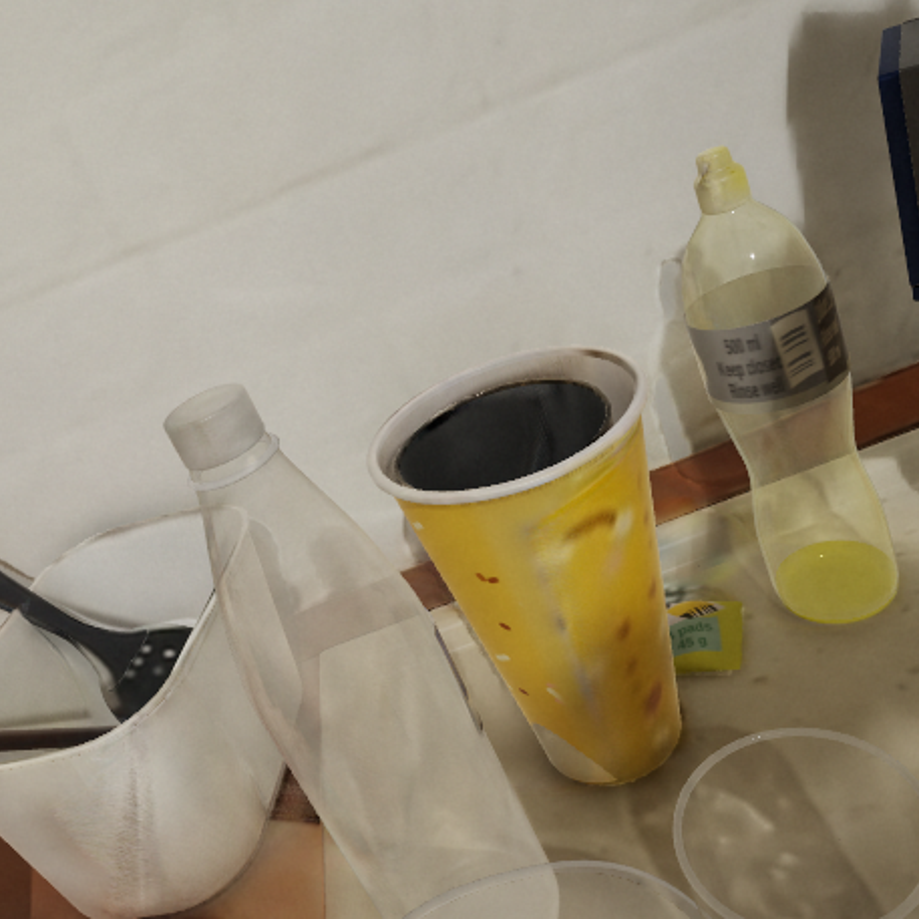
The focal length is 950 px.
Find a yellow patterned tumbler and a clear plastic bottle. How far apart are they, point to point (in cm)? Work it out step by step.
Yellow patterned tumbler: at (547, 560), depth ≈ 35.4 cm
Clear plastic bottle: at (377, 700), depth ≈ 30.4 cm
Offset in the image plane ≈ 7.3 cm
Depth offset = 35.4 - 30.4 = 5.0 cm
Distance = √(offset in the image plane² + depth offset²) = √(7.3² + 5.0²) = 8.8 cm
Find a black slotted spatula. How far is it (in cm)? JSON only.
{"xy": [133, 666], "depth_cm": 51.9}
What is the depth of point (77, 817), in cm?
40.4
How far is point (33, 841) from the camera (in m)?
0.416
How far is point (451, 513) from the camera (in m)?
0.349
